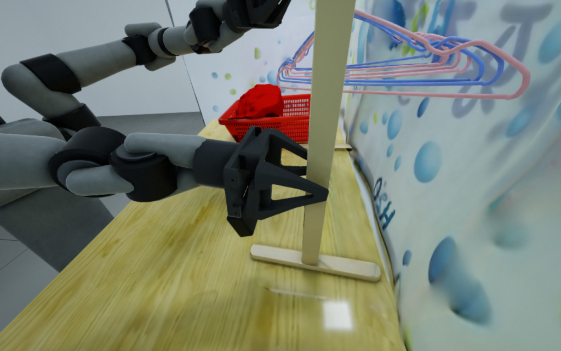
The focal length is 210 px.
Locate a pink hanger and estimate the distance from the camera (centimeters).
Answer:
(520, 65), 16.0 centimeters

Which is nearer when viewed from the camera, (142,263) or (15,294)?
(142,263)

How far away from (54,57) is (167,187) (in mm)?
540

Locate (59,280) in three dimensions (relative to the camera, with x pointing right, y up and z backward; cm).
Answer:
(-40.7, -19.4, -38.9)

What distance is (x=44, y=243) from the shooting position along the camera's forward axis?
0.51 metres

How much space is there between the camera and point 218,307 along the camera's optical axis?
1.059 ft

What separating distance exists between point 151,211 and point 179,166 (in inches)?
14.11

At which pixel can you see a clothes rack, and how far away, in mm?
[323, 143], 214 mm

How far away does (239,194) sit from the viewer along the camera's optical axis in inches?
9.40

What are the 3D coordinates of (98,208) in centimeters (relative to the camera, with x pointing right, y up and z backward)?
(-51.5, -9.2, -59.7)

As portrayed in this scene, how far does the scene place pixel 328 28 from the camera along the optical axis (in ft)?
0.51

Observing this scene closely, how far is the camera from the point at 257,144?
232 mm

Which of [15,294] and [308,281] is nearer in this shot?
[308,281]

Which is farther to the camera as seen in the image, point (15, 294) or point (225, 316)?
point (15, 294)

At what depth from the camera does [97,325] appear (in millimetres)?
319

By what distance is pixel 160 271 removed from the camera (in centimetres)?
38.4

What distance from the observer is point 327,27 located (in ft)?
0.51

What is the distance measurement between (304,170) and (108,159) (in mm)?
209

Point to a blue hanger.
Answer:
(499, 72)

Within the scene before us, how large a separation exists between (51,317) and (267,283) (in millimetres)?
347
